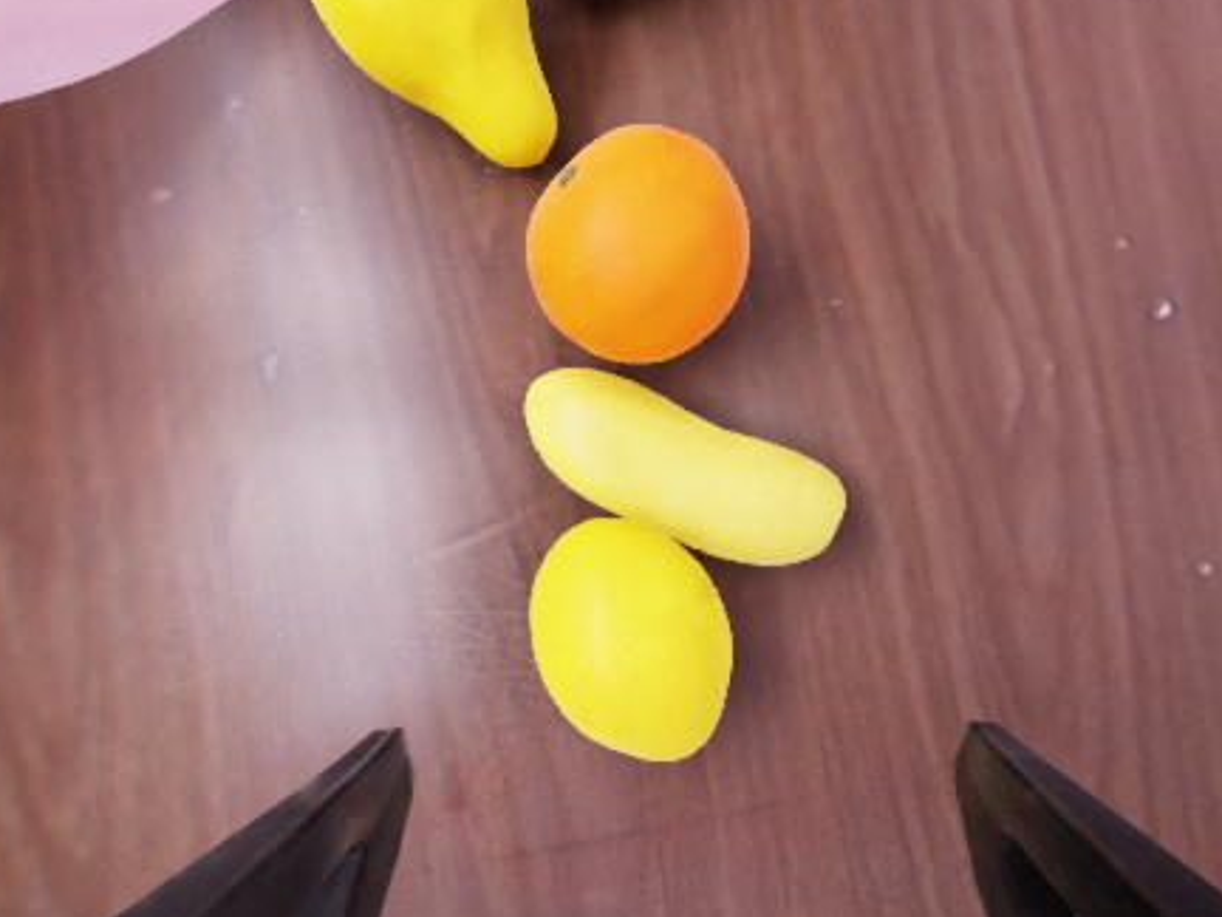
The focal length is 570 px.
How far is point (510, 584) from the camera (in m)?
0.217
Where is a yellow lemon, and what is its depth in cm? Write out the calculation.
Pixel: (618, 646)
Edges: (603, 744), (657, 529)
Size in the image = sqrt((657 - 603)^2 + (744 - 529)^2) = 222 px
True size ≈ 6.5 cm
Distance from the camera = focal length * true size / size in the image = 570 * 6.5 / 222 = 16.7 cm
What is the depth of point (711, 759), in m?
0.218
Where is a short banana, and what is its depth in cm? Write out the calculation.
Pixel: (618, 454)
Edges: (526, 405), (831, 537)
Size in the image = sqrt((831 - 526)^2 + (537 - 405)^2) = 332 px
True size ≈ 11.1 cm
Distance from the camera = focal length * true size / size in the image = 570 * 11.1 / 332 = 19.1 cm
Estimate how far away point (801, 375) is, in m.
0.225
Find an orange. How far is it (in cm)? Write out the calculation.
Pixel: (671, 225)
Edges: (558, 328), (722, 164)
Size in the image = sqrt((722 - 558)^2 + (328 - 164)^2) = 232 px
True size ≈ 6.8 cm
Distance from the camera = focal length * true size / size in the image = 570 * 6.8 / 232 = 16.7 cm
